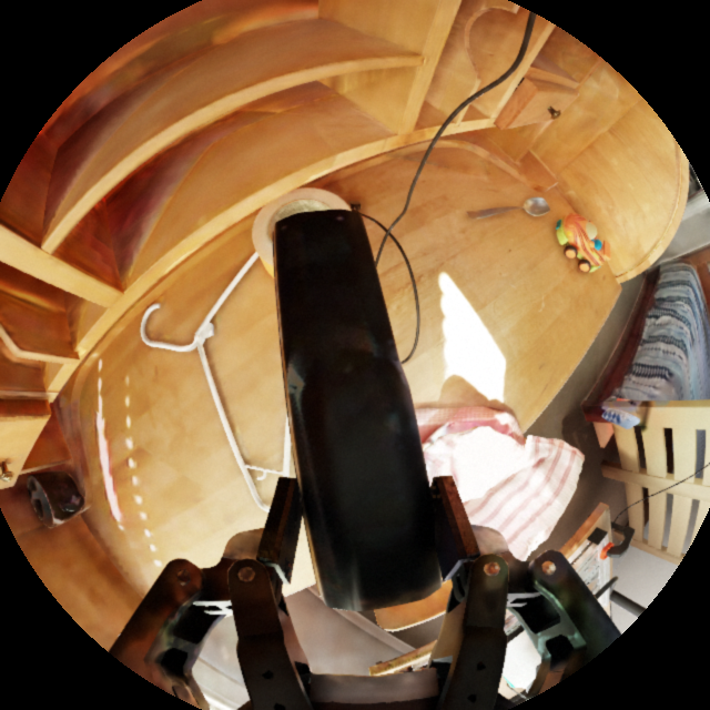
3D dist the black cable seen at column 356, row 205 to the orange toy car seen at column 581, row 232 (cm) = 39.8
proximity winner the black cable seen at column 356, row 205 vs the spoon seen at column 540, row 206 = black cable
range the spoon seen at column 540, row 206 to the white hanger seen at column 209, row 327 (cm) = 58.8
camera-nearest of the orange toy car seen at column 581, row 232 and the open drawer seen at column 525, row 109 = open drawer
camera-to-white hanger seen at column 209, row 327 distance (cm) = 29.1
